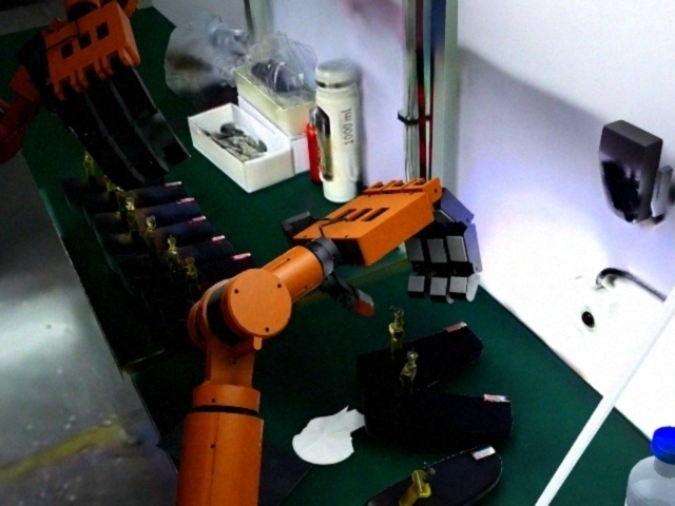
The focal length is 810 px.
- Estimate depth: the white box at (277, 166). In feet, please.
- 5.3 ft
- Estimate depth: the white cloth at (332, 432). In feet, please.
- 3.5 ft
- Estimate depth: the white tall bottle at (336, 167). In feet, please.
- 4.9 ft
- Estimate depth: point (70, 80). In feet, please.
- 3.5 ft
